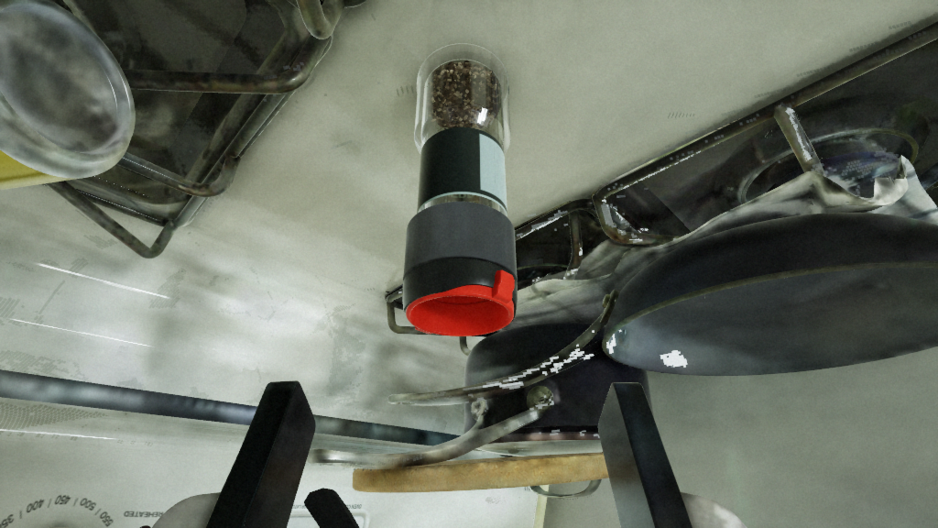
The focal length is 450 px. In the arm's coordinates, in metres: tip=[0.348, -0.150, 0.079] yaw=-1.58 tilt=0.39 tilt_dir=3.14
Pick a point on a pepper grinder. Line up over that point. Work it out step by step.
Pepper grinder: pixel (477, 287)
Where the gripper would land: (459, 37)
Error right in the picture ≈ 0.007 m
Error up in the picture ≈ -0.005 m
Picture right, in the arm's axes = (cos(yaw), sin(yaw)) = (cos(-1.58), sin(-1.58)) = (-0.009, -1.000)
Picture up, in the arm's axes = (-sin(yaw), cos(yaw)) = (1.000, -0.009)
Move = error right × picture right + error up × picture up = 0.007 × (-0.009, -1.000) + (-0.005) × (1.000, -0.009) = (-0.005, -0.007) m
Goal = tip + move = (0.348, -0.150) + (-0.005, -0.007) = (0.343, -0.157) m
Length of the move = √((-0.005)² + (-0.007)²) = 0.009 m
Lined up before the move (within 0.02 m)? 0.009 < 0.02, so yes
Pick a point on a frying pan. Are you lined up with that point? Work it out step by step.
Frying pan: pixel (768, 282)
Where the gripper would land: (459, 37)
Error right in the picture ≈ 0.203 m
Error up in the picture ≈ -0.147 m
Picture right, in the arm's axes = (cos(yaw), sin(yaw)) = (cos(-1.58), sin(-1.58)) = (-0.009, -1.000)
Picture up, in the arm's axes = (-sin(yaw), cos(yaw)) = (1.000, -0.009)
Move = error right × picture right + error up × picture up = 0.203 × (-0.009, -1.000) + (-0.147) × (1.000, -0.009) = (-0.149, -0.202) m
Goal = tip + move = (0.348, -0.150) + (-0.149, -0.202) = (0.199, -0.352) m
Length of the move = √((-0.149)² + (-0.202)²) = 0.251 m
Lined up (within 0.02 m)? 0.251 ≥ 0.02, so no
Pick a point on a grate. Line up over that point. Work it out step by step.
Grate: pixel (533, 225)
Where the gripper would land: (459, 37)
Error right in the picture ≈ 0.048 m
Error up in the picture ≈ -0.138 m
Picture right, in the arm's axes = (cos(yaw), sin(yaw)) = (cos(-1.58), sin(-1.58)) = (-0.009, -1.000)
Picture up, in the arm's axes = (-sin(yaw), cos(yaw)) = (1.000, -0.009)
Move = error right × picture right + error up × picture up = 0.048 × (-0.009, -1.000) + (-0.138) × (1.000, -0.009) = (-0.138, -0.047) m
Goal = tip + move = (0.348, -0.150) + (-0.138, -0.047) = (0.210, -0.197) m
Length of the move = √((-0.138)² + (-0.047)²) = 0.146 m
Lined up before the move (within 0.02 m)? 0.146 ≥ 0.02, so no
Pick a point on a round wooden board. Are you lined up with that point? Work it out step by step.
Round wooden board: pixel (522, 469)
Where the gripper would land: (459, 37)
Error right in the picture ≈ 0.030 m
Error up in the picture ≈ -0.120 m
Picture right, in the arm's axes = (cos(yaw), sin(yaw)) = (cos(-1.58), sin(-1.58)) = (-0.009, -1.000)
Picture up, in the arm's axes = (-sin(yaw), cos(yaw)) = (1.000, -0.009)
Move = error right × picture right + error up × picture up = 0.030 × (-0.009, -1.000) + (-0.120) × (1.000, -0.009) = (-0.120, -0.029) m
Goal = tip + move = (0.348, -0.150) + (-0.120, -0.029) = (0.228, -0.179) m
Length of the move = √((-0.120)² + (-0.029)²) = 0.123 m
Lined up (within 0.02 m)? 0.123 ≥ 0.02, so no
